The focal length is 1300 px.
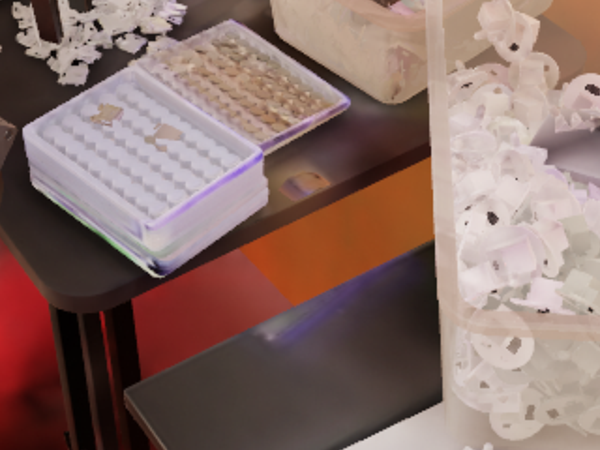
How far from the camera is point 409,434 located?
0.73m

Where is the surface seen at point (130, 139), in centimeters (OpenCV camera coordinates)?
(-11.0, -5.5, 83.5)

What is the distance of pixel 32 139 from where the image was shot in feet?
2.72

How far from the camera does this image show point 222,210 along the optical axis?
81.7cm

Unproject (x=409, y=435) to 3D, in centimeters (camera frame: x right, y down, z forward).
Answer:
(6.1, 11.9, 72.6)

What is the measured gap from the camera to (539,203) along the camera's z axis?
27.78 inches

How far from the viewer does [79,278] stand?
32.06 inches

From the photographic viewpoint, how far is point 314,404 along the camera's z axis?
0.75 meters

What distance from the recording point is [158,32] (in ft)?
3.25

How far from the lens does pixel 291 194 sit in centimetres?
87.5

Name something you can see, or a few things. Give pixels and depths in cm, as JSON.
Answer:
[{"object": "clear bin", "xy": [540, 261], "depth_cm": 66.6}]

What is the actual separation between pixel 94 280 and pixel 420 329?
0.21 meters
